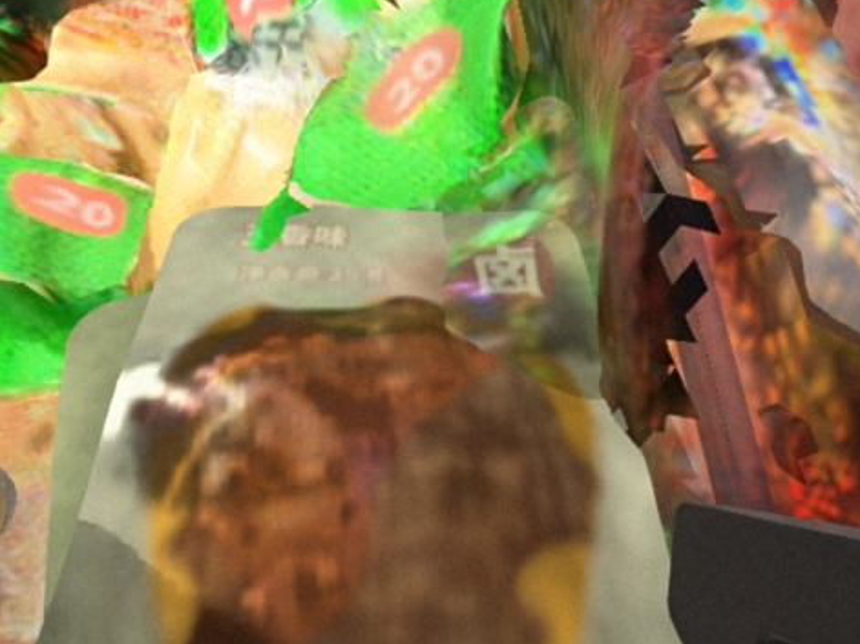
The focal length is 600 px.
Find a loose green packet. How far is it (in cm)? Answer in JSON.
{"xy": [386, 110], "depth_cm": 12.5}
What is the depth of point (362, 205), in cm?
12.6
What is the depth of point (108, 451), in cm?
8.4
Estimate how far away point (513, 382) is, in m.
0.087
